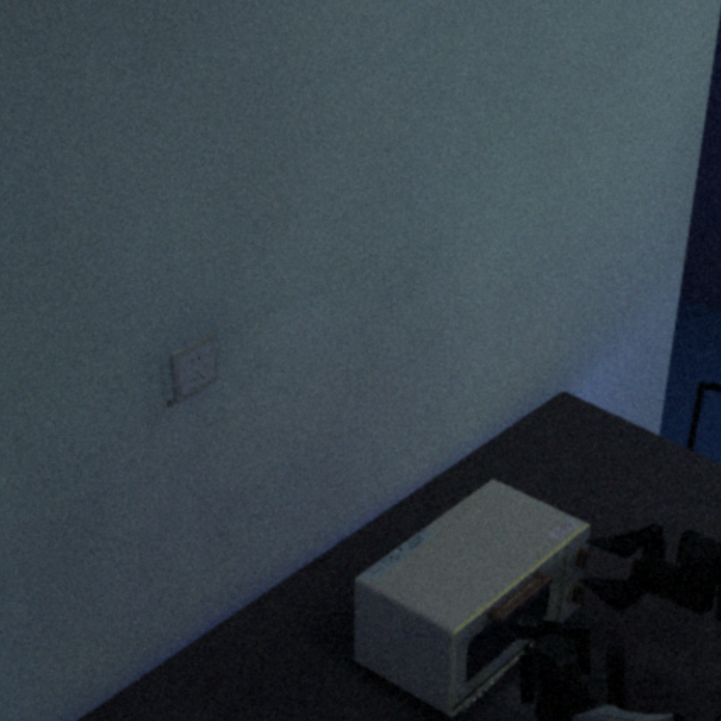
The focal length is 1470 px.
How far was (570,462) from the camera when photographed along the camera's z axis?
9.439 feet

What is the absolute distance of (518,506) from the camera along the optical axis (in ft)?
7.903

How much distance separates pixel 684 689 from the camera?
2.316m

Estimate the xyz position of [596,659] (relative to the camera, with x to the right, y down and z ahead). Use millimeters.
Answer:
(391, 495, 2381)

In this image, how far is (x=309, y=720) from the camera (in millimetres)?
2262

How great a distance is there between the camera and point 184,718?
2268 mm

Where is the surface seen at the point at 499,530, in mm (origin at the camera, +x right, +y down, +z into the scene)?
(225, 275, 2353)

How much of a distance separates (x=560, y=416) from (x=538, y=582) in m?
0.809

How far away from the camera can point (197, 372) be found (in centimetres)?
220.5

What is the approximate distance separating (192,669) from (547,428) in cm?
97.0

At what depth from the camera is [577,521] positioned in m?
2.372

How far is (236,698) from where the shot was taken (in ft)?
7.567

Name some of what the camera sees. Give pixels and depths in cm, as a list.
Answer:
- toaster oven [431,603]: 219.5 cm
